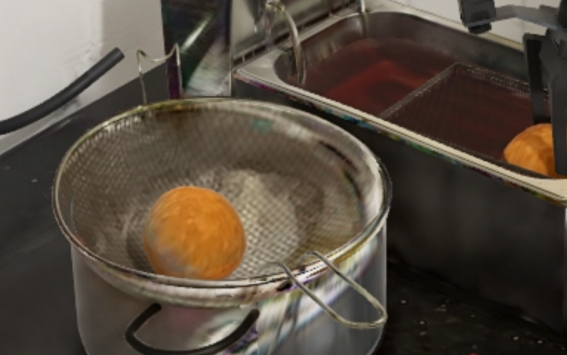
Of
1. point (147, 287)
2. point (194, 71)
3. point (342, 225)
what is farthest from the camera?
point (194, 71)

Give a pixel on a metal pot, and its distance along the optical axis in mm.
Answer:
(125, 345), 1719 mm

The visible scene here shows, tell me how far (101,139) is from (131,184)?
0.137 ft

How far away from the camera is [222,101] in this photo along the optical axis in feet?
6.106

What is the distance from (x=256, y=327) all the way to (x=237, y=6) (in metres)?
0.319

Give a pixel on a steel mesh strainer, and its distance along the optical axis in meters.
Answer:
(313,161), 1.845 meters

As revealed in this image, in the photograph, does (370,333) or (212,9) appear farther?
(212,9)

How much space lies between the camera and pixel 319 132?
1.844 metres

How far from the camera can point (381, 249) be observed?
68.78 inches

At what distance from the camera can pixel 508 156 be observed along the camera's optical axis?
1.811m

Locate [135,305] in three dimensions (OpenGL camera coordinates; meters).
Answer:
(-0.105, -0.091, -1.693)

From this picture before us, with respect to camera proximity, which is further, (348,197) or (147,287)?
(348,197)

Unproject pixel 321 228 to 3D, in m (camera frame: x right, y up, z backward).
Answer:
(0.029, -0.039, -1.810)

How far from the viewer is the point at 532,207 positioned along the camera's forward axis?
1.741 meters

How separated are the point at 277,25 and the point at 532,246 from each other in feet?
1.038

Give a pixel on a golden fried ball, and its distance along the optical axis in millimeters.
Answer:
[199, 219], 1725 millimeters

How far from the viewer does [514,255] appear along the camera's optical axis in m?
1.774

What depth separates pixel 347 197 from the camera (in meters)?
1.812

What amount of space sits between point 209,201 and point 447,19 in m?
0.333

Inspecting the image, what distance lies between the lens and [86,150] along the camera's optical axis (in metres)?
1.808

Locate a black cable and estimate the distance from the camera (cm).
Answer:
(2, 126), 196.3 cm
